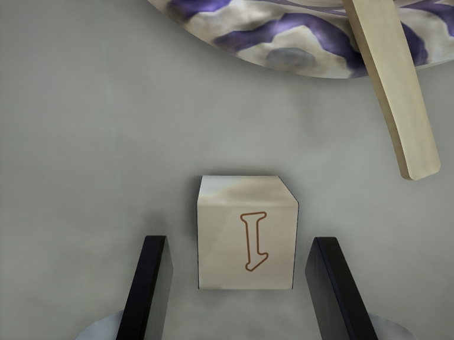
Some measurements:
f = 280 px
**Question:** Please check if the fingers are aligned to point (210, 53) within 0.024 meters.
**Answer:** No.

**Question:** Give the along-axis distance from the fingertip plane to point (210, 53). Measure in m. No need to be exact.
**Answer:** 0.04

**Question:** So how far away from us is point (423, 239) in this picture, in m? No need to be exact.
**Answer:** 0.12

**Question:** How far must the jaws travel forward to reach the level of point (185, 18), in m? No need to be exact.
**Answer:** 0.01

**Question:** does the gripper need to shift left to line up with point (185, 18)
**Answer:** Yes.

